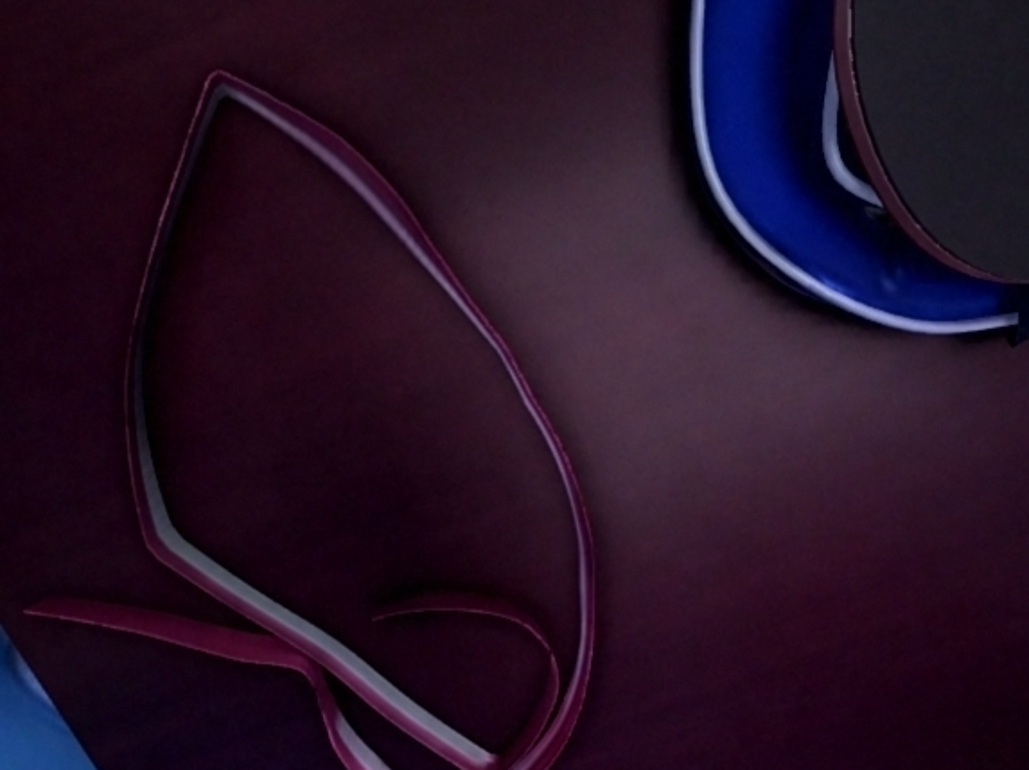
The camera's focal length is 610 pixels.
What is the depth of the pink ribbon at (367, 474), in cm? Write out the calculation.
Physical span: about 21.2 cm
Edges: (129, 343), (594, 599)
Span in pixels = sqrt((594 - 129)^2 + (599 - 343)^2) = 531 px
Distance from the camera = focal length * physical span / span in pixels = 610 * 21.2 / 531 = 24.4 cm
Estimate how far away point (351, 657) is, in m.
0.266
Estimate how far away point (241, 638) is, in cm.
26.3
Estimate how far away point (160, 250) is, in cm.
22.6
